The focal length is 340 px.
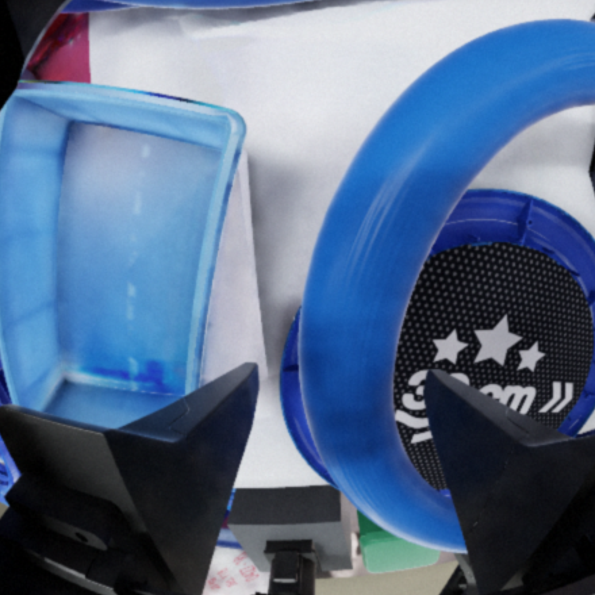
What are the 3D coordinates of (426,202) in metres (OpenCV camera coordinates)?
(0.036, -0.027, 0.088)

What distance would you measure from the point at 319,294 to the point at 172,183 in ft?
0.418

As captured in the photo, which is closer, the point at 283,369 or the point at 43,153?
the point at 43,153

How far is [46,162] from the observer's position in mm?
151

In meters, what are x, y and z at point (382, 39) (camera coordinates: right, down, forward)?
(0.049, -0.169, 0.171)

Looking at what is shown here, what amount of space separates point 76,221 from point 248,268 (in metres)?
0.116

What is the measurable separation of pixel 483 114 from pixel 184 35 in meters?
0.212

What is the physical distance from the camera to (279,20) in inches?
6.79

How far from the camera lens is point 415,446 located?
0.815 ft

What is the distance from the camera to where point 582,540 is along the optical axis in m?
0.032

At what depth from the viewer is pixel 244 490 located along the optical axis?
1.282 feet

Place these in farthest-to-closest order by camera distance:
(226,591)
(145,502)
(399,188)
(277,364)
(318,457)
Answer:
1. (226,591)
2. (318,457)
3. (277,364)
4. (399,188)
5. (145,502)

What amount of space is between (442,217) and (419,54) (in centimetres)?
16.0

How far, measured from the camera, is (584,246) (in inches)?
7.52

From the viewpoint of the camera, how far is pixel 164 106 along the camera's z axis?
0.358 feet

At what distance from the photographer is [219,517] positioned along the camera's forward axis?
0.073 meters

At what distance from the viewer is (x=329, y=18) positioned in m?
0.169

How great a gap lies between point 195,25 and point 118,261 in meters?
0.170

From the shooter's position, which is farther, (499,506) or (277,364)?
(277,364)

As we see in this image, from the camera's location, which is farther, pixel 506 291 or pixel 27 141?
pixel 506 291

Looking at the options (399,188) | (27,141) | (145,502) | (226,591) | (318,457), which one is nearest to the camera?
(145,502)

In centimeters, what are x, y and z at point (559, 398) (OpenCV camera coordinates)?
(22.8, 8.5, 22.3)
